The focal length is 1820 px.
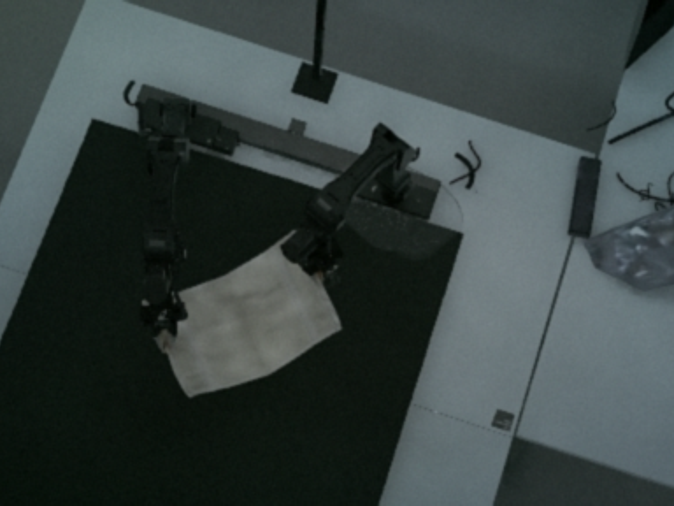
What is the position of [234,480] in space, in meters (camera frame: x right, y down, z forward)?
(-0.243, 0.539, 4.309)

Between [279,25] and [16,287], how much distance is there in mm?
1456

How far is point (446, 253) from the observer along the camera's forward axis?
4519 millimetres

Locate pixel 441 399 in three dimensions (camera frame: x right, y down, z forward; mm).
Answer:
(253, 356, 4409)

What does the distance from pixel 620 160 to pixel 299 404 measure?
3.428ft

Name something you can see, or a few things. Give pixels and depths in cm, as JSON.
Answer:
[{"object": "clear plastic bag", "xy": [383, 225], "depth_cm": 451.6}, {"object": "power supply", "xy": [580, 218], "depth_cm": 454.0}]

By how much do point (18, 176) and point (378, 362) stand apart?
3.338 feet

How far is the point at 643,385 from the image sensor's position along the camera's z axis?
444.1 centimetres

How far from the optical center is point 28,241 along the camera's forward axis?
450.1cm

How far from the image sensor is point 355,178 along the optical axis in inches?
158.46

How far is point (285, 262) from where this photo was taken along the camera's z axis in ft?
14.103

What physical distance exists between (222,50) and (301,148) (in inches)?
13.83

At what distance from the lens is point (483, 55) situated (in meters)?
5.524

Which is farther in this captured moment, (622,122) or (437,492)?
(622,122)

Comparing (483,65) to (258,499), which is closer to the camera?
(258,499)

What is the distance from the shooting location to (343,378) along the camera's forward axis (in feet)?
14.443

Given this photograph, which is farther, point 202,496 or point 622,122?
point 622,122

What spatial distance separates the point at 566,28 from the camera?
5.565m
